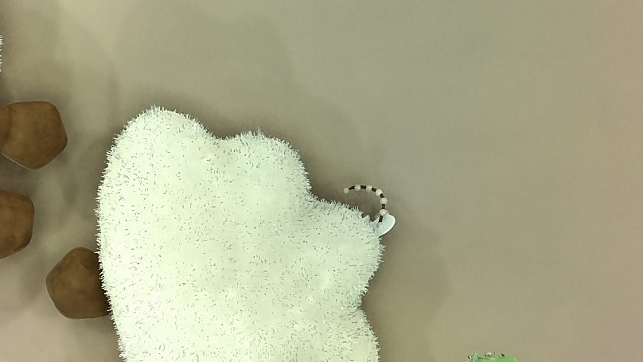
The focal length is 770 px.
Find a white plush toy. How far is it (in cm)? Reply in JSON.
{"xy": [188, 264], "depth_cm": 18.1}
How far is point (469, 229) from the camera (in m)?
0.226
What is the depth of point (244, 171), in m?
0.187
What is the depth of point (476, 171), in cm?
22.4
